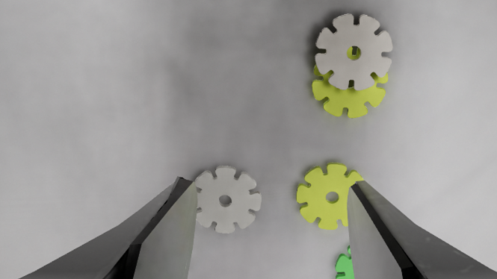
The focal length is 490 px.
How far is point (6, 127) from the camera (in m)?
0.210
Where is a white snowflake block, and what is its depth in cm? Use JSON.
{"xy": [351, 70], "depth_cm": 20.0}
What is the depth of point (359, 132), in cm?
21.2
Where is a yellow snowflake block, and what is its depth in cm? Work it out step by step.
Position in the image: (320, 207)
Edge pixels: (319, 217), (337, 162)
Size in pixels = sqrt((337 - 319)**2 + (217 - 162)**2) = 58 px
Real size ~ 2.7 cm
Distance from the camera = focal length * real size / size in pixels = 490 * 2.7 / 58 = 22.8 cm
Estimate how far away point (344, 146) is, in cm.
21.3
